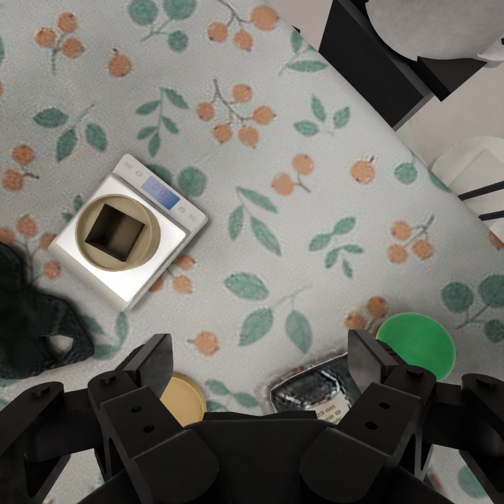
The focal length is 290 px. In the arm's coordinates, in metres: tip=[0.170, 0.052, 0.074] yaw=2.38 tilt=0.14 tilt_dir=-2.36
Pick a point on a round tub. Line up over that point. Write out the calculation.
Round tub: pixel (118, 228)
Where the gripper would land: (258, 301)
Gap right in the image ≈ -0.130 m
Gap up in the image ≈ 0.076 m
Image right, in the arm's axes = (cos(yaw), sin(yaw)) = (cos(2.38), sin(2.38)) = (-0.724, 0.690)
Image up, in the arm's axes = (-sin(yaw), cos(yaw)) = (-0.690, -0.724)
Move = gap right * image right + gap up * image up = -0.130 * (-0.724, 0.690) + 0.076 * (-0.690, -0.724) = (0.042, -0.145) m
Goal = tip + move = (0.170, 0.052) + (0.042, -0.145) = (0.212, -0.093) m
Length of the move = sqrt(0.042^2 + (-0.145)^2) = 0.151 m
Lined up before the move (within 0.02 m)? 0.151 >= 0.02, so no
